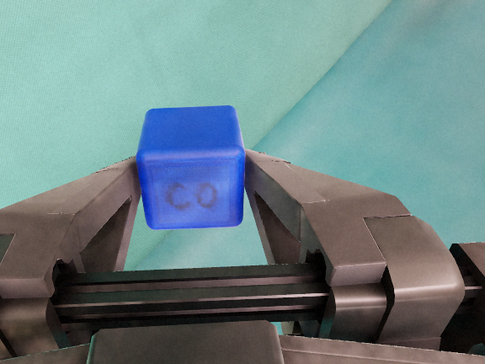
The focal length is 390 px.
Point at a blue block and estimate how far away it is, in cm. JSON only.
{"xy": [171, 163], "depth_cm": 14.1}
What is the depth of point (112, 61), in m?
0.29
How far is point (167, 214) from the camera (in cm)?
15.5
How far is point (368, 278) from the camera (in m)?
0.08
